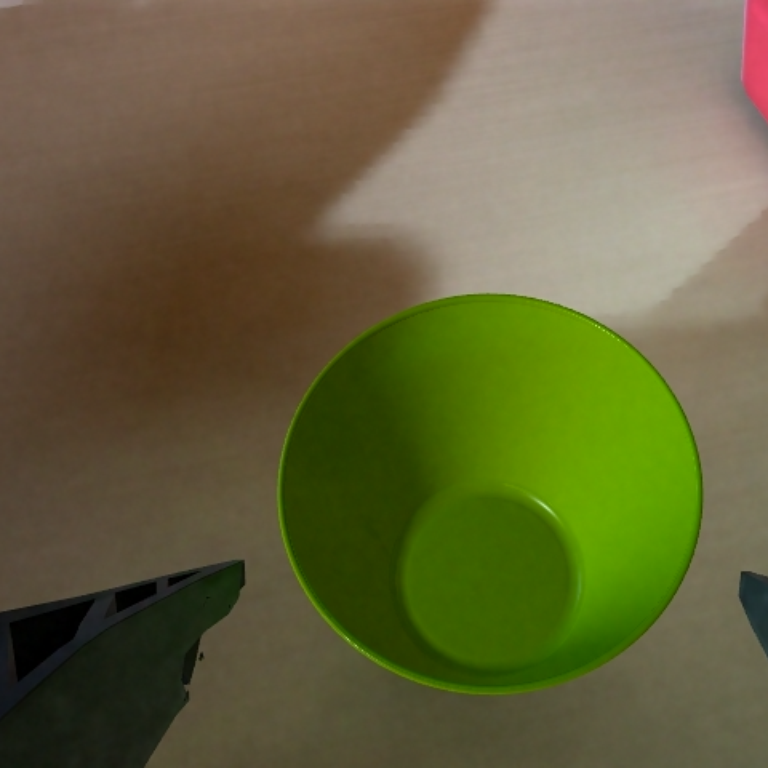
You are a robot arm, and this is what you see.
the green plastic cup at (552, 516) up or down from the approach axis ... Down.
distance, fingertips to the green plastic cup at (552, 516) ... 3.6 inches.
